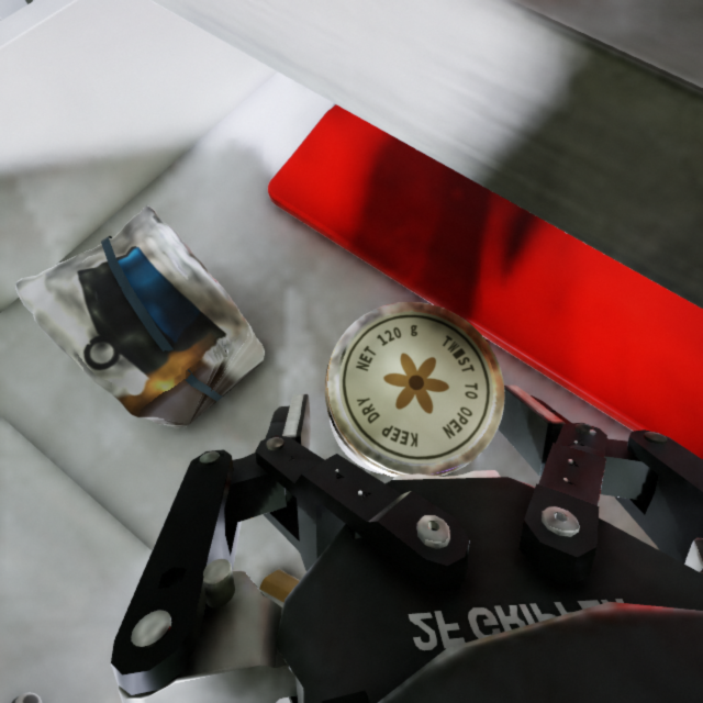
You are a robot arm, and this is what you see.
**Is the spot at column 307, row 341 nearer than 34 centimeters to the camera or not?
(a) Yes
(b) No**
a

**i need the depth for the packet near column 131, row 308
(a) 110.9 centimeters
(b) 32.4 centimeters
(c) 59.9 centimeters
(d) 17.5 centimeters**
d

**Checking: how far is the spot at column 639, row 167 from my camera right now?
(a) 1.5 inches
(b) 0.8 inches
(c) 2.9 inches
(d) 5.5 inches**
c

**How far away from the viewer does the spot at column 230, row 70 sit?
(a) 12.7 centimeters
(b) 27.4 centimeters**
b

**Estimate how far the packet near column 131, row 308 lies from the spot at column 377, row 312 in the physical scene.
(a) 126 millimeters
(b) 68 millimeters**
a

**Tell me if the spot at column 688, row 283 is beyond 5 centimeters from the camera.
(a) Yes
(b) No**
a

